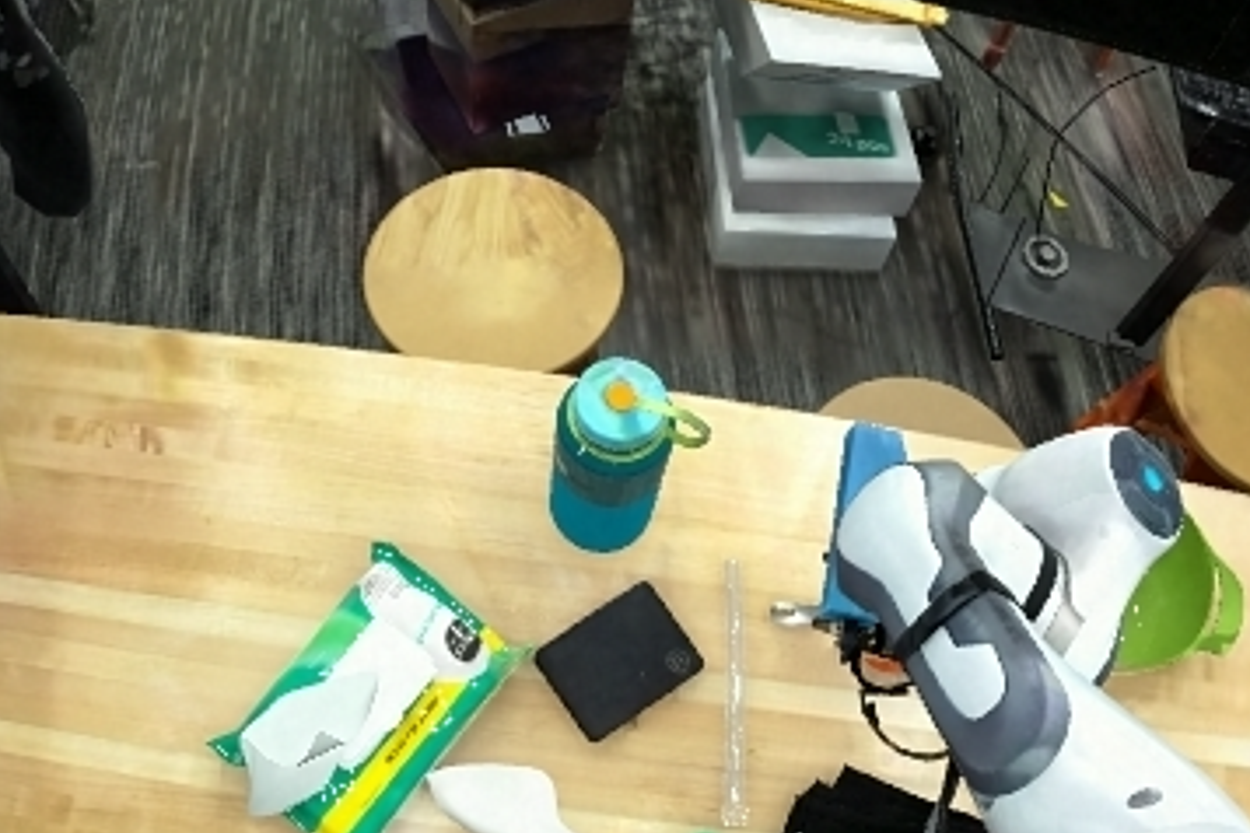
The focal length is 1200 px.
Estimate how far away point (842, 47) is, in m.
1.845
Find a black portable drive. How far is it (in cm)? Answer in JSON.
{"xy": [610, 652], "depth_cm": 99.9}
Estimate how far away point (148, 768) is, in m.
0.961
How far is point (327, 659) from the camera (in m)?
0.940
